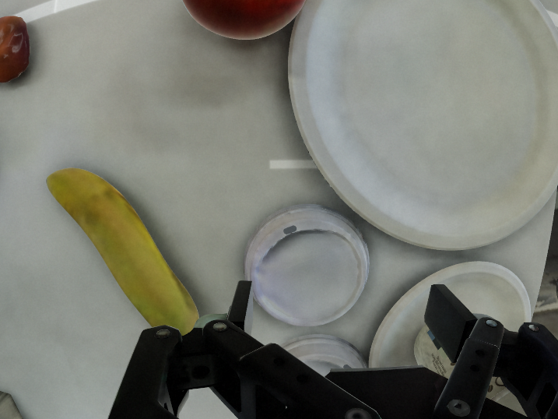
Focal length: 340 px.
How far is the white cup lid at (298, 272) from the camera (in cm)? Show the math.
Real span ≈ 8.3 cm
Edges: (263, 308), (350, 220)
Span in the image = √((350 − 263)² + (308 − 220)²) = 124 px
Depth = focal length × real span / span in the image = 340 × 8.3 / 124 = 22.8 cm
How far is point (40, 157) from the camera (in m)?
0.210
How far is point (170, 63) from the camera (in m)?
0.198
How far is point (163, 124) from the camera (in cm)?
21.0
